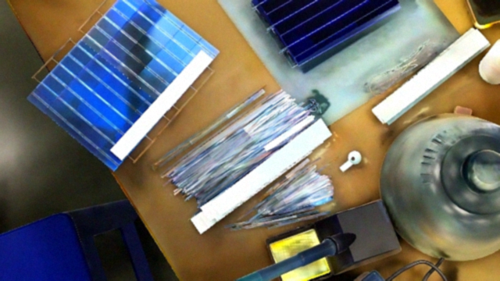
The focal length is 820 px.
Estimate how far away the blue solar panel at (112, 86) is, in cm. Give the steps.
Actual size ≈ 21.8 cm
Opposite edges: (71, 135), (174, 14)
Size in pixels = sqrt((174 - 71)^2 + (135 - 14)^2) = 159 px
Depth = focal length * actual size / size in pixels = 820 * 21.8 / 159 = 112.4 cm
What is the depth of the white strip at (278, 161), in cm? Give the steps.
Actual size ≈ 18.2 cm
Opposite edges: (216, 209), (326, 126)
Size in pixels = sqrt((326 - 216)^2 + (209 - 126)^2) = 138 px
Depth = focal length * actual size / size in pixels = 820 * 18.2 / 138 = 108.1 cm
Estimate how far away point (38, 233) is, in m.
1.36
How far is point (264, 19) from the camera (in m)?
1.11
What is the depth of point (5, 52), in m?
1.93
